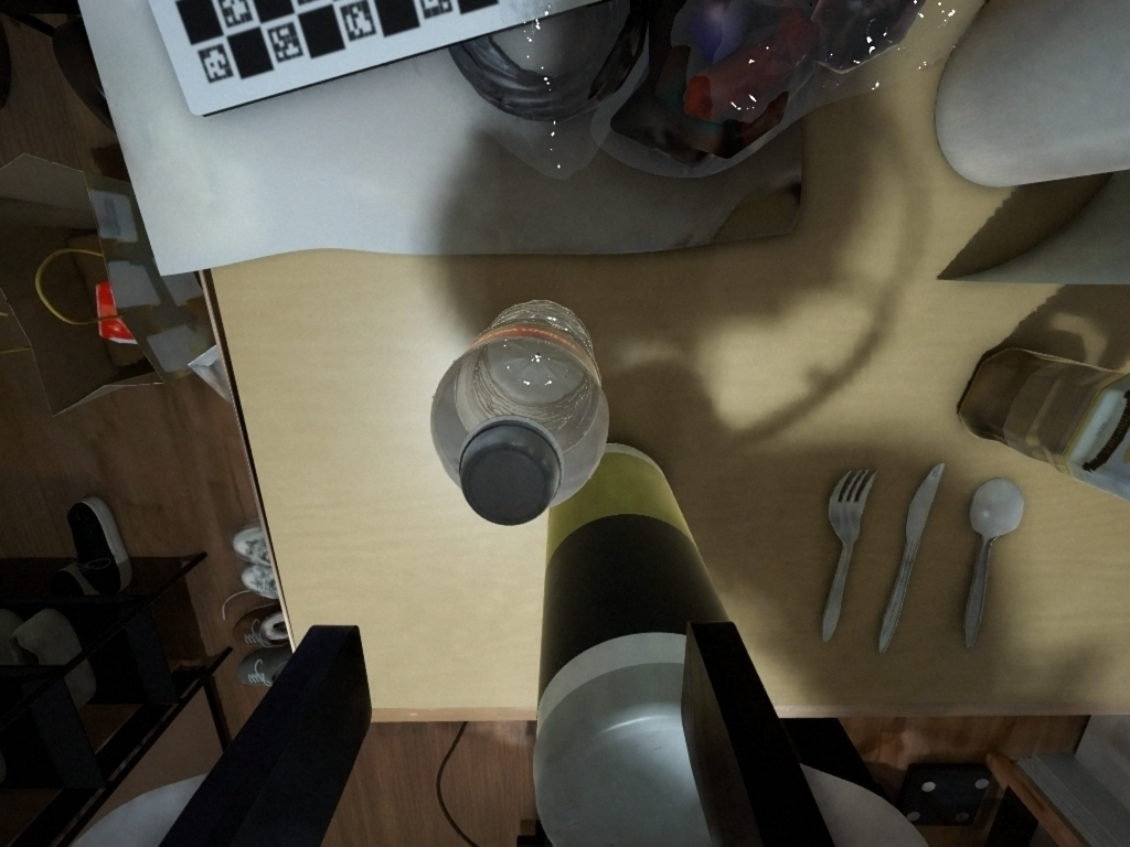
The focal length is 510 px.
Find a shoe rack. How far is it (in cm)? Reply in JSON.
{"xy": [28, 750], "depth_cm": 96.5}
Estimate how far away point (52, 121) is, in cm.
95.5
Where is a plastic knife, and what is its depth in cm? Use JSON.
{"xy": [894, 606], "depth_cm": 38.9}
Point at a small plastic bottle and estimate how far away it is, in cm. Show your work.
Location: (563, 383)
Endpoints: (439, 383), (609, 415)
Span in pixels = √((609 − 439)² + (415 − 383)²) = 173 px
True span ≈ 5.9 cm
Distance from the camera = focal length × true span / span in pixels = 510 × 5.9 / 173 = 17.4 cm
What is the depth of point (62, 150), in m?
0.971
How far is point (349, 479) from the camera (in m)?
0.358
